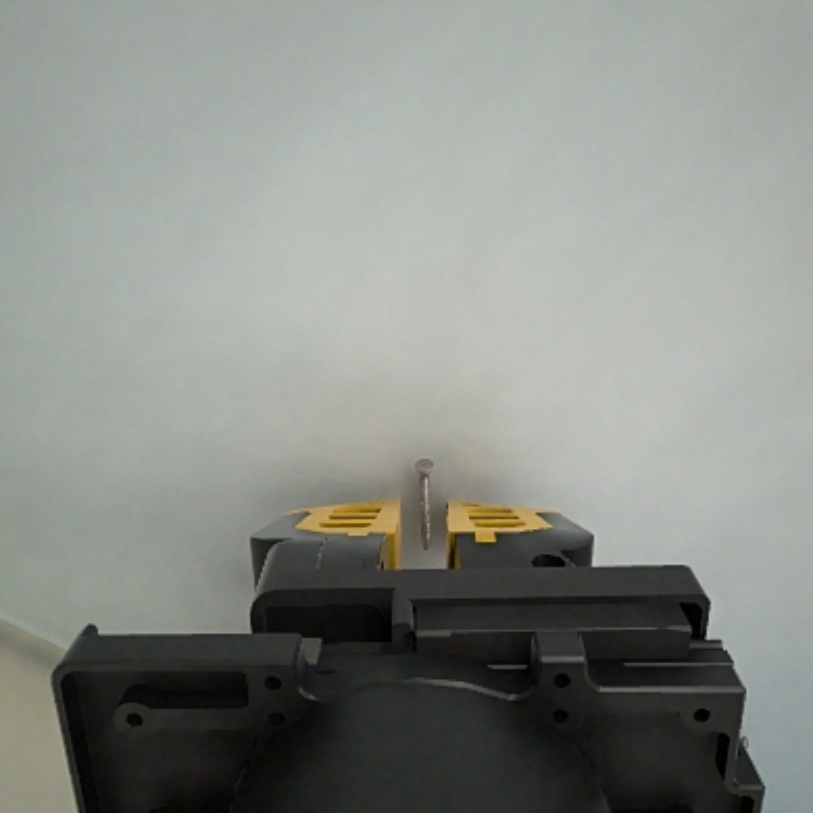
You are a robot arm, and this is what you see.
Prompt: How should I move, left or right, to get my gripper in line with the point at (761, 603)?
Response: right

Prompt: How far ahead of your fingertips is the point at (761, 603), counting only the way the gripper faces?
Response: approximately 0.8 cm

